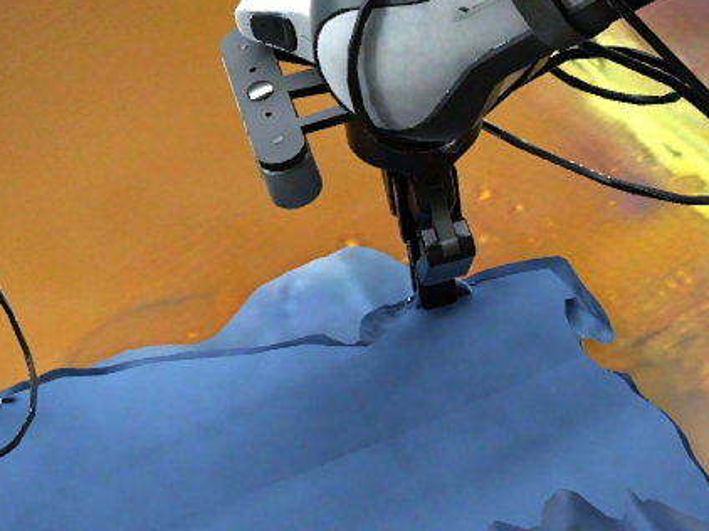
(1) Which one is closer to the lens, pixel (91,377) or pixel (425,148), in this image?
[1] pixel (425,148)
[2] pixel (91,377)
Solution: 1
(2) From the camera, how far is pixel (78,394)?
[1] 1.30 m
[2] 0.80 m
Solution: 1
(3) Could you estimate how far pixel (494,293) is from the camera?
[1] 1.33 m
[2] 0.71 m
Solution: 1
